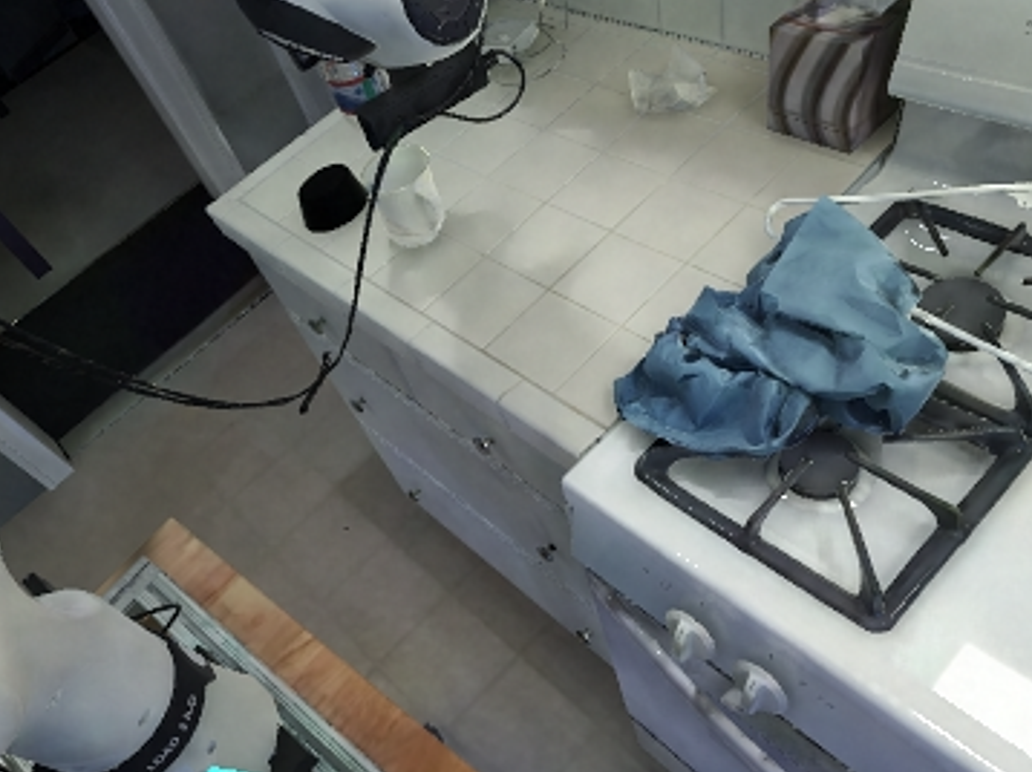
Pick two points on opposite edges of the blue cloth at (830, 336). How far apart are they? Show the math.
Real span ≈ 24.0 cm
Endpoints: (689, 447), (910, 274)
Span in pixels = √((910 − 689)² + (447 − 274)²) = 281 px
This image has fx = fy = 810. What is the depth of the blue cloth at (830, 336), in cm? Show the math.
Depth = focal length × real span ÷ span in pixels = 810 × 24.0 ÷ 281 = 69.2 cm
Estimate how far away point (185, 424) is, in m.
2.35
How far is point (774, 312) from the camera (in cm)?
74.6
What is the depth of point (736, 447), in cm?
71.0
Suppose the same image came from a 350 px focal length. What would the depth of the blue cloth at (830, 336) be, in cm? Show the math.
Depth = focal length × real span ÷ span in pixels = 350 × 24.0 ÷ 281 = 29.9 cm
